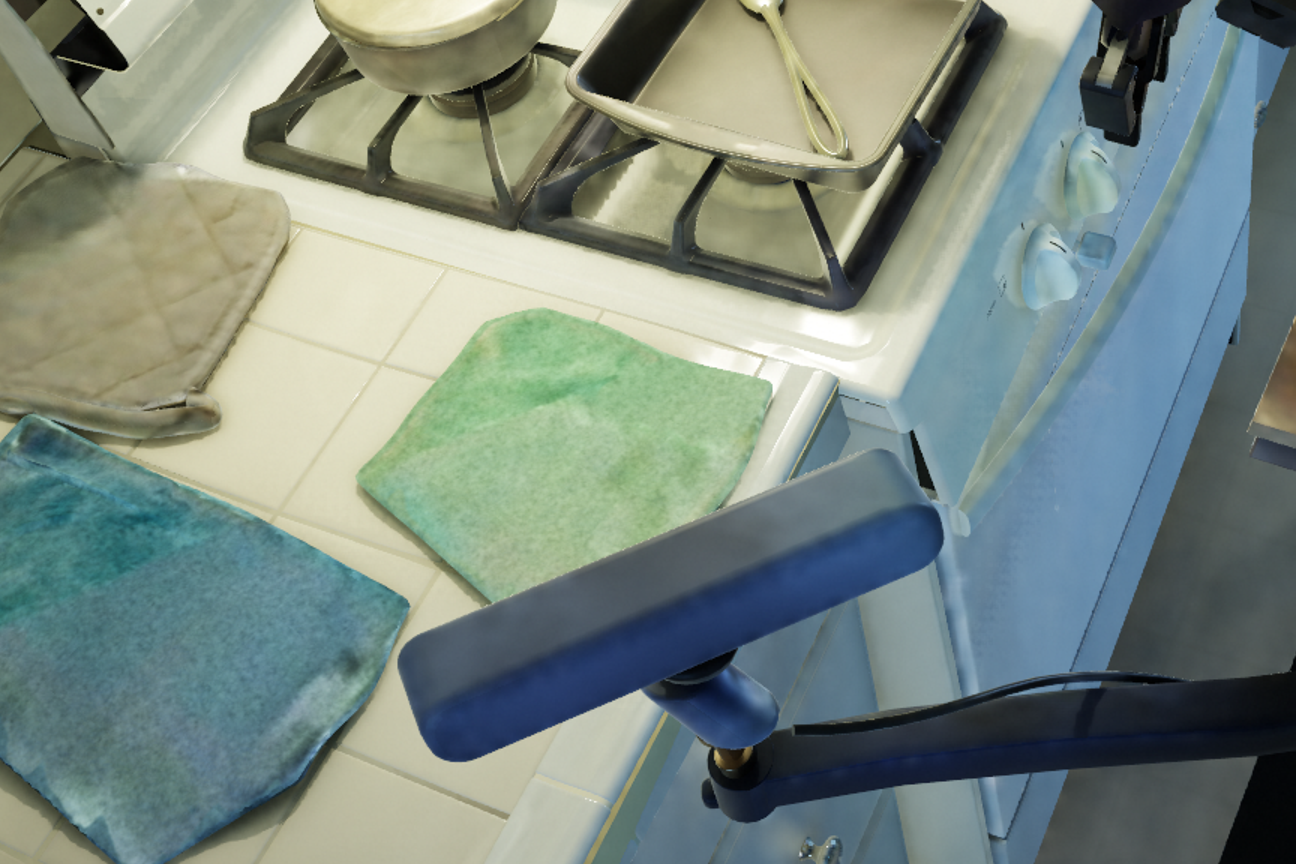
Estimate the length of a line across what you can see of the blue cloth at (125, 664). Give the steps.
True span ~ 18.7 cm
Edge pixels: (50, 803), (217, 498)
Apparent span = sqrt((217 - 50)**2 + (803 - 498)**2) = 348 px
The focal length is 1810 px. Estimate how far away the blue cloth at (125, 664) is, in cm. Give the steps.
Distance = focal length * true span / apparent span = 1810 * 18.7 / 348 = 97.3 cm
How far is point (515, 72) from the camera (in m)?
1.243
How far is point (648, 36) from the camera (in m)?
1.172
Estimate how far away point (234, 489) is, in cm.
103.9
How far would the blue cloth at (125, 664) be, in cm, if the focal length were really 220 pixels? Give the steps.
Distance = focal length * true span / apparent span = 220 * 18.7 / 348 = 11.8 cm
